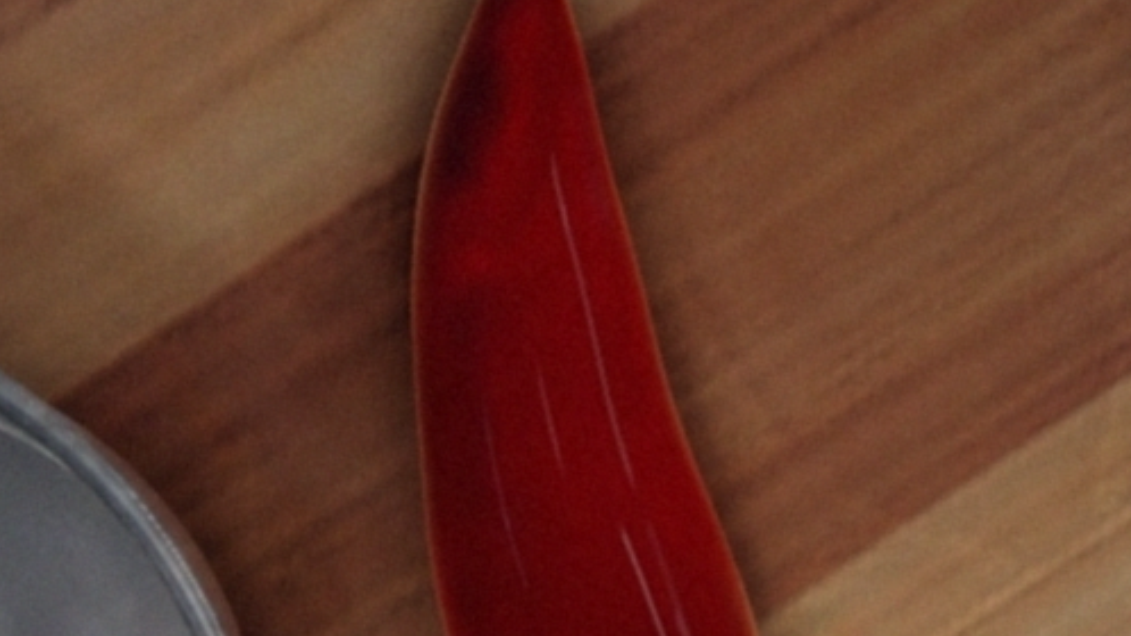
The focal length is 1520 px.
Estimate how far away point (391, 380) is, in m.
0.156
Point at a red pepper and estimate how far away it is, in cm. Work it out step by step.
Location: (596, 566)
Edges: (424, 509), (683, 429)
Apparent size = √((683 − 424)² + (509 − 429)²) = 271 px
Real size ≈ 2.5 cm
Distance = focal length × real size / apparent size = 1520 × 2.5 / 271 = 14.0 cm
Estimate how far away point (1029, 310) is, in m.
0.156
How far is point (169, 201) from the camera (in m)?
0.154
